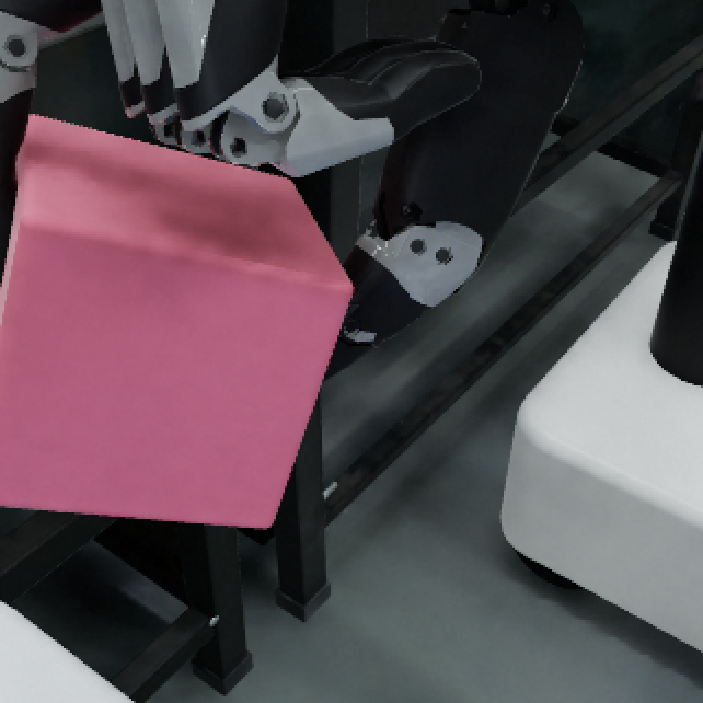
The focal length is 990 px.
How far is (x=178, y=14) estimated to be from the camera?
0.137 m

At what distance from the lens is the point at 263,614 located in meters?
1.185

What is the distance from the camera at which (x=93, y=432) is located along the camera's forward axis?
18.9cm

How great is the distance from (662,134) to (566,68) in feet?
5.412

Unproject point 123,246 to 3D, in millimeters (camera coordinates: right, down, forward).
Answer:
(-38, -17, 173)

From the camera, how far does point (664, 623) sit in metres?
1.089

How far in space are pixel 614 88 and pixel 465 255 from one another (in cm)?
167.0

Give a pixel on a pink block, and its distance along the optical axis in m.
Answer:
(141,259), 0.175 m

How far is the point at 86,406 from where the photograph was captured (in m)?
0.186

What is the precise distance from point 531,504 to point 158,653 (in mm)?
438

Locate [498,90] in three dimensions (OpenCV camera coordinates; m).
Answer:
(0.032, -0.055, 0.210)

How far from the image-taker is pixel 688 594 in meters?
1.042

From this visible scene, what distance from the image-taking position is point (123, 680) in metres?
0.964

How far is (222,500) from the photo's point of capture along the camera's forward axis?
0.204 meters
